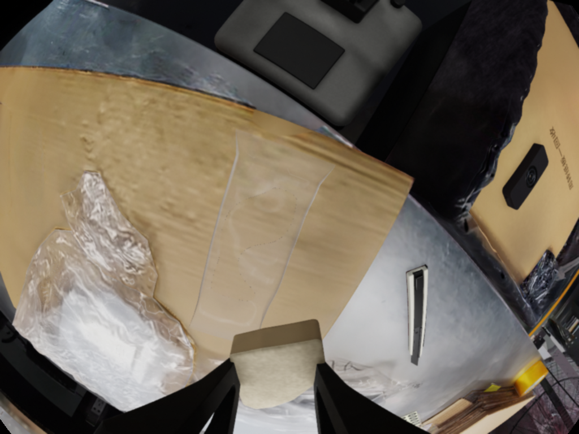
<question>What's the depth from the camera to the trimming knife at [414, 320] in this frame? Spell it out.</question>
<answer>two hundred nine millimetres</answer>
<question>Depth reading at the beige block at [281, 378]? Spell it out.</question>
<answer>ninety-four millimetres</answer>
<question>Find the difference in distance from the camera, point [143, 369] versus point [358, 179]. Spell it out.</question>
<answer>thirty-eight millimetres</answer>
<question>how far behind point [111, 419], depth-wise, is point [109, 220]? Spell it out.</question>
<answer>one hundred thirty-four millimetres</answer>
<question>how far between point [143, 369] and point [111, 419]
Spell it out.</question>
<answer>two hundred thirty-eight millimetres</answer>
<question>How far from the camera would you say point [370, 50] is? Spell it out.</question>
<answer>five hundred thirty-four millimetres</answer>
